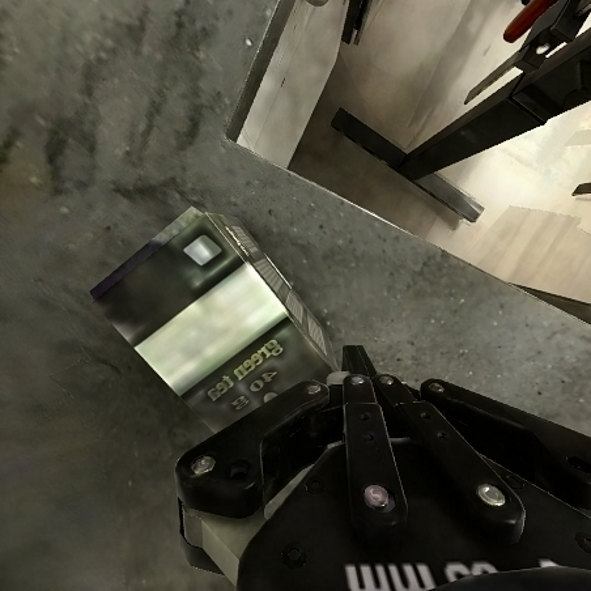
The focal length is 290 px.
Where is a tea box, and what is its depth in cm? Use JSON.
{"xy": [216, 270], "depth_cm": 16.9}
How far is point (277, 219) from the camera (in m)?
0.248
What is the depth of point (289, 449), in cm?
11.2
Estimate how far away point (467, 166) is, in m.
1.090
